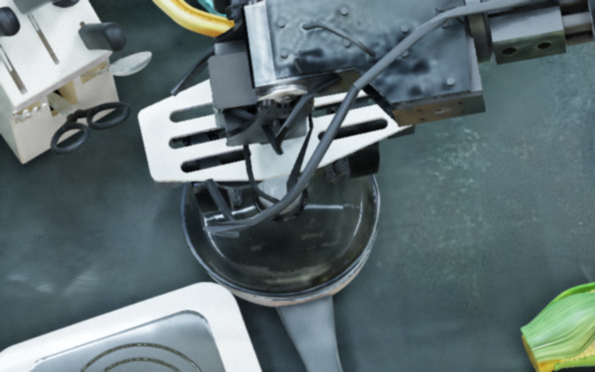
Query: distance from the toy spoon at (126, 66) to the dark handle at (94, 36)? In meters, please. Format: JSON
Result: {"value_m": 0.06}
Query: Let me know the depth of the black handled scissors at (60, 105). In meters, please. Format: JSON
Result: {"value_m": 1.33}
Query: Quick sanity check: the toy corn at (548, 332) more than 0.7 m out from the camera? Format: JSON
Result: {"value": true}
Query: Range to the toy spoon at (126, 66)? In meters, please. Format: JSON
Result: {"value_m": 1.30}
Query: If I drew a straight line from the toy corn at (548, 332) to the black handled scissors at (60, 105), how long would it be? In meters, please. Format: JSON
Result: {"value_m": 0.33}
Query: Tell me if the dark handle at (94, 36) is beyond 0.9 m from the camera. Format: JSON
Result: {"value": true}
